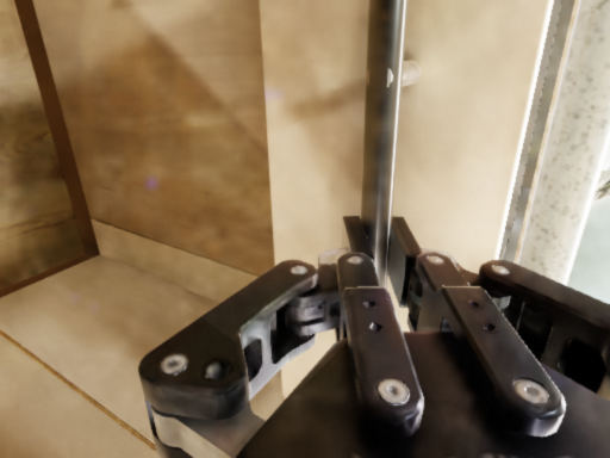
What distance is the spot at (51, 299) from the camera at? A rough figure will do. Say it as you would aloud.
Sixty-four centimetres.
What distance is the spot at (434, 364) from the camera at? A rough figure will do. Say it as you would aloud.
Nine centimetres.
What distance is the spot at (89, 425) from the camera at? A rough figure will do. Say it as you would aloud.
Forty-two centimetres.
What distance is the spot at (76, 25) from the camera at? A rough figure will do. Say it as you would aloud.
Fifty-six centimetres.
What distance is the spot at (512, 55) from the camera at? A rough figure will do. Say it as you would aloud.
Thirteen centimetres.
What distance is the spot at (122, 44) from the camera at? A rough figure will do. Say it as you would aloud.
Fifty-three centimetres.
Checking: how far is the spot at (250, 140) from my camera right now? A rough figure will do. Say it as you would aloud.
Forty-six centimetres.
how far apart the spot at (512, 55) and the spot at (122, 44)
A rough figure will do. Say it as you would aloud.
Fifty-four centimetres.
